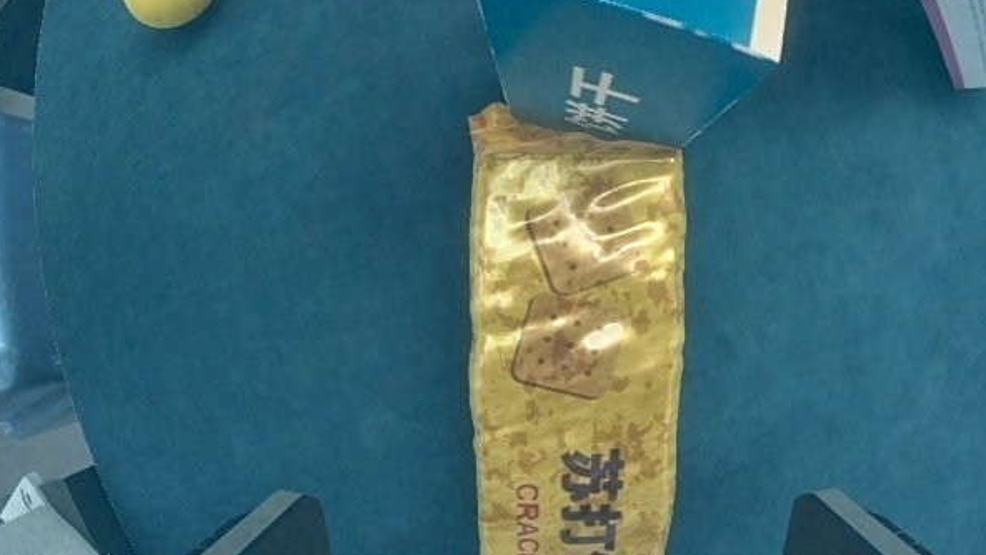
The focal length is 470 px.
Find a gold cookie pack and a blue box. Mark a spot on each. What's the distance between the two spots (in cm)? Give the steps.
Gold cookie pack: at (585, 240), depth ≈ 11.6 cm
Blue box: at (658, 37), depth ≈ 6.7 cm
Offset across the image ≈ 3.1 cm
Depth offset = 11.6 - 6.7 = 4.9 cm
Distance = √(offset across the image² + depth offset²) = √(3.1² + 4.9²) = 5.8 cm
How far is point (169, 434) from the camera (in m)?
0.153
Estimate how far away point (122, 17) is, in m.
0.154
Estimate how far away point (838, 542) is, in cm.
5.4
